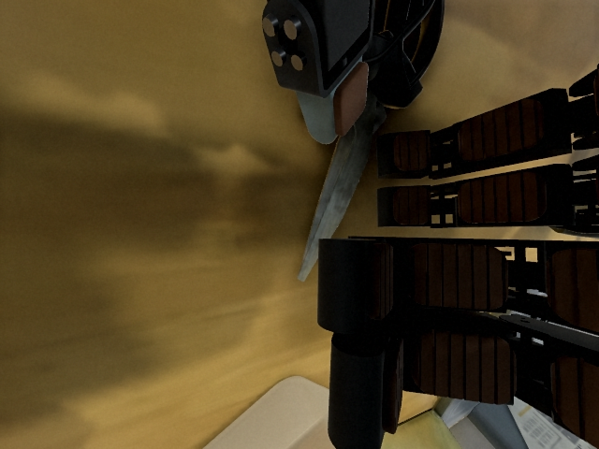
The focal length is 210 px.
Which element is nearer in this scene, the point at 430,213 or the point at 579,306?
the point at 579,306

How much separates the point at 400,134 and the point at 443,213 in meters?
0.044

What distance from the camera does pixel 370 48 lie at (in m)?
0.085

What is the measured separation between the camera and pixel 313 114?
79 mm

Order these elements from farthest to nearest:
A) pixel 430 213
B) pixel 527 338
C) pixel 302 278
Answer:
pixel 302 278 → pixel 430 213 → pixel 527 338

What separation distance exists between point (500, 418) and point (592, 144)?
2.356 ft

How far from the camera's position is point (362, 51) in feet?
0.229

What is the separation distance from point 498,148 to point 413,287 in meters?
0.067

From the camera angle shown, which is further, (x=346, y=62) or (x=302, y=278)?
(x=302, y=278)

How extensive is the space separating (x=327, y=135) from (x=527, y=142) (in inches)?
2.75

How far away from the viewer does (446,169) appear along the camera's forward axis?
9.9cm

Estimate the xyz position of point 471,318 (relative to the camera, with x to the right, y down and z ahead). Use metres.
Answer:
(0.054, 0.029, 0.066)

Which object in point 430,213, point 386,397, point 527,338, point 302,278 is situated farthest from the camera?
point 302,278

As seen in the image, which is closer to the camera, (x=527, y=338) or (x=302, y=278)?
(x=527, y=338)

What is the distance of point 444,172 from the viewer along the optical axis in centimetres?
10.0

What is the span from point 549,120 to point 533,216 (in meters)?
0.033

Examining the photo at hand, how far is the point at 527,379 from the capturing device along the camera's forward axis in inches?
2.42

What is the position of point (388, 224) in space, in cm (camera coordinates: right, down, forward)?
(4.3, 0.0, 10.2)

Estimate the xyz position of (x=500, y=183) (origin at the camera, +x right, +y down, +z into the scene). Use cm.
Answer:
(7.6, -1.5, 8.0)

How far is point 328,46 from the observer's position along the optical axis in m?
0.054

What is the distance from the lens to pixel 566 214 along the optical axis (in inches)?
2.81

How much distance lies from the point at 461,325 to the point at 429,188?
62 millimetres

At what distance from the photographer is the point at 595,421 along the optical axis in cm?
4.5
